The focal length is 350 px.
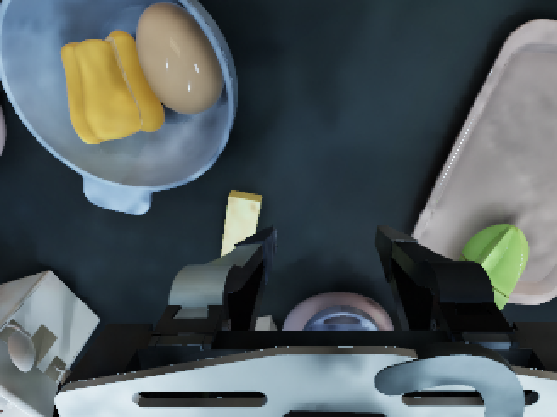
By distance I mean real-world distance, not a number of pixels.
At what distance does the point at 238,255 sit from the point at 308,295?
7.63 inches

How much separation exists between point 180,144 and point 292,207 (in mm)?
97

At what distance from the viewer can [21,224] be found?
0.316m

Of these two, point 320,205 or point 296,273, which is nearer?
point 320,205

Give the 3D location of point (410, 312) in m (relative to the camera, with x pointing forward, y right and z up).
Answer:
(0.152, 0.059, -0.045)

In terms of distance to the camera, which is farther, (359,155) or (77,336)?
(77,336)

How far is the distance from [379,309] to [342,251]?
0.067 m

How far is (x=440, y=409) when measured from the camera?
9.3cm

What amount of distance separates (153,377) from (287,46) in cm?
18.8

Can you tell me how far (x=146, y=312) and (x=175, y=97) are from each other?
0.817 ft

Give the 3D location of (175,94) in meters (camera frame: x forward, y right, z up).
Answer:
(0.190, -0.054, 0.063)

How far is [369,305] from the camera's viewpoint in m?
0.310

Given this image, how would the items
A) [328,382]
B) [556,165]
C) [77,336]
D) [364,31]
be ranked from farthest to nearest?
[77,336]
[556,165]
[364,31]
[328,382]

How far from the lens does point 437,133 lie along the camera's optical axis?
231 millimetres

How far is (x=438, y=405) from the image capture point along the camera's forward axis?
0.093 meters

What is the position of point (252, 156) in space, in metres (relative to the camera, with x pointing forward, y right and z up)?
(0.257, -0.017, 0.040)

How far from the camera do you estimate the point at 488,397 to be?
9.0 centimetres

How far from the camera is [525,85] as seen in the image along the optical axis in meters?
0.203

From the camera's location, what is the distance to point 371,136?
238mm

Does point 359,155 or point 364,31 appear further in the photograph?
point 359,155

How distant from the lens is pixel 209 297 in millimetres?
125

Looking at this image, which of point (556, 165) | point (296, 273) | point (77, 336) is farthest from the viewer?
point (77, 336)

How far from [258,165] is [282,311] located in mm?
161
